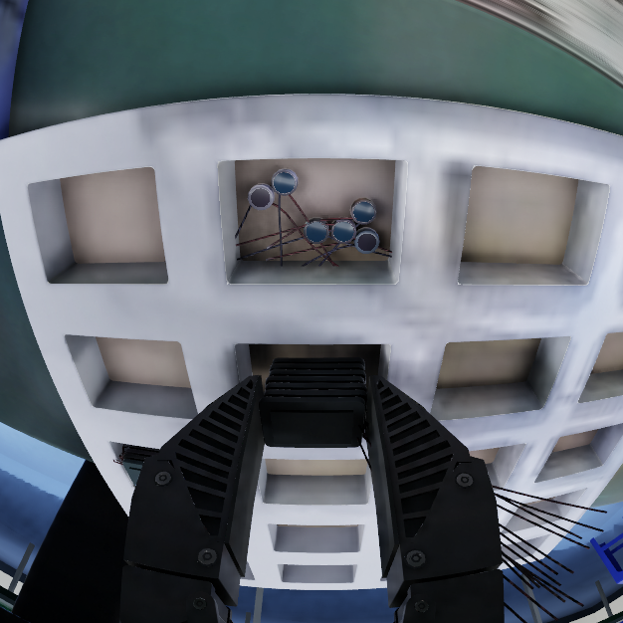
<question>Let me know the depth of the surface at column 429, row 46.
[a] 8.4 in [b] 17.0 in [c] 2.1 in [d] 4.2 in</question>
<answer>d</answer>
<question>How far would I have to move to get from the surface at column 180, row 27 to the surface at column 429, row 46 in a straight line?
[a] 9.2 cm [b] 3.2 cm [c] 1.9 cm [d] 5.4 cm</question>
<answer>a</answer>
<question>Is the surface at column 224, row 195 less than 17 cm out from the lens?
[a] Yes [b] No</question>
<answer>a</answer>
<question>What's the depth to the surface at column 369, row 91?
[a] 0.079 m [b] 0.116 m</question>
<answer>b</answer>
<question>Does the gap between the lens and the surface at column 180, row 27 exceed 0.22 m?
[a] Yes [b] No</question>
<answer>b</answer>
